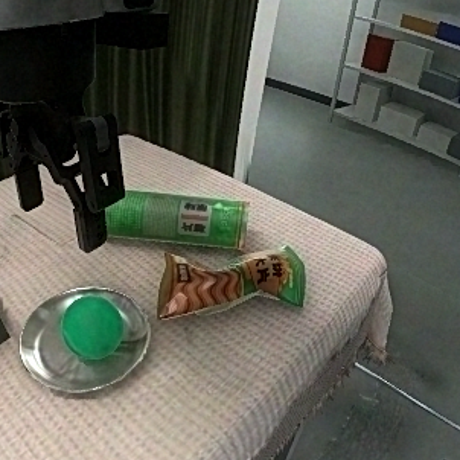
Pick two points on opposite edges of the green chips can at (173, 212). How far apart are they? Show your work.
True size ≈ 6.0 cm
Opposite edges: (171, 241), (175, 194)
Size in the image = sqrt((175 - 171)^2 + (241 - 194)^2) = 47 px
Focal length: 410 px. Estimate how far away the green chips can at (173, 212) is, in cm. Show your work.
Depth = focal length * true size / size in the image = 410 * 6.0 / 47 = 52.3 cm
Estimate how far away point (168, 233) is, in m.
0.51
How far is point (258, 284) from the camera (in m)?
0.46
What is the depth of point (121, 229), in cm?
49.8
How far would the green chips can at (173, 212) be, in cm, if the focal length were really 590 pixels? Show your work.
Depth = focal length * true size / size in the image = 590 * 6.0 / 47 = 75.3 cm
